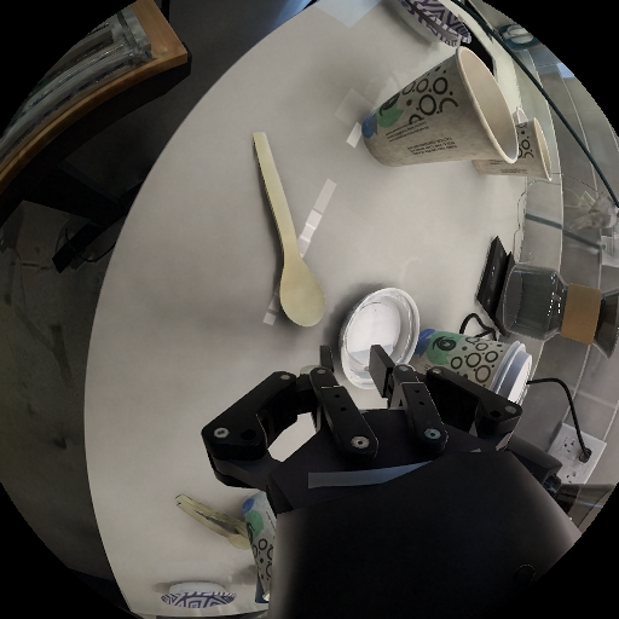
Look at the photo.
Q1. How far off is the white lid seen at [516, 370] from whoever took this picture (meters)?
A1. 0.143 meters

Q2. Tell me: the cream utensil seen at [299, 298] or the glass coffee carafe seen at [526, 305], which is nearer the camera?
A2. the cream utensil

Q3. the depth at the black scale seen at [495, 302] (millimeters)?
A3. 317 millimeters

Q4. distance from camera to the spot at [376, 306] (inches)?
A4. 8.4 inches

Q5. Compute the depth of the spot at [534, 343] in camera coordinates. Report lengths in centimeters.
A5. 32.4 centimeters

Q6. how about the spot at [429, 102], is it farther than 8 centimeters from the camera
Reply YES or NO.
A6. YES

